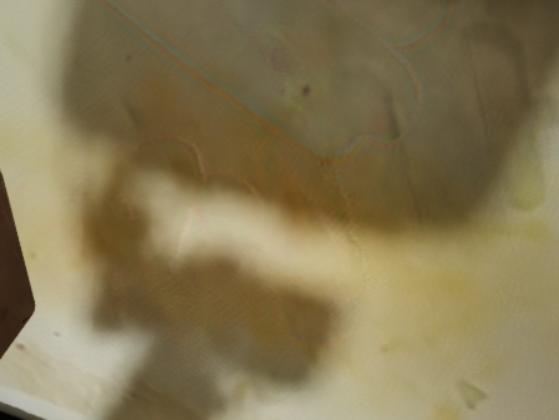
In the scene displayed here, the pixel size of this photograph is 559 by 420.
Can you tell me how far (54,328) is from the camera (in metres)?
0.24

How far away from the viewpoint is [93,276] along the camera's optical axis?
0.23m

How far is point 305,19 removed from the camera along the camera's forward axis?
0.17 m

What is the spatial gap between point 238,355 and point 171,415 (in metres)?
0.04

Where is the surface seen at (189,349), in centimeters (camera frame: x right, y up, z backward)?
(-3.3, -5.2, -23.0)

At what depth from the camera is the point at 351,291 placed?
0.21 meters

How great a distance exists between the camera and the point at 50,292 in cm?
23.2

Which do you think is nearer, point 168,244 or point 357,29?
point 357,29

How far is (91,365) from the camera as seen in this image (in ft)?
0.79

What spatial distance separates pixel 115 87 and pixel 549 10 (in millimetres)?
135

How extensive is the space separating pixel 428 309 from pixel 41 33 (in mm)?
156

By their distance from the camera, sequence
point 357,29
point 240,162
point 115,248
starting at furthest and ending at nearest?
point 115,248 → point 240,162 → point 357,29

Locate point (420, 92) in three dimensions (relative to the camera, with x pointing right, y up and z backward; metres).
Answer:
(0.043, 0.036, -0.177)

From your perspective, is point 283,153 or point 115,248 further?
point 115,248

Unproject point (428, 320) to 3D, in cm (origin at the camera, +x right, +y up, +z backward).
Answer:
(5.2, -3.8, -20.6)

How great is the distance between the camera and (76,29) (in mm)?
191

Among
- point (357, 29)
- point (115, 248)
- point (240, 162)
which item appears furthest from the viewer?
point (115, 248)

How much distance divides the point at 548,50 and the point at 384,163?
5.9 centimetres

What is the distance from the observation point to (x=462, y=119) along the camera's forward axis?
0.18 m

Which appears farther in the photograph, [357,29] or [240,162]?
[240,162]

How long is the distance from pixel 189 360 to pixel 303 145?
0.10m

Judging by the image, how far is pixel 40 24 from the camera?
19.2cm

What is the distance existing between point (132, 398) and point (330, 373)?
0.264 ft
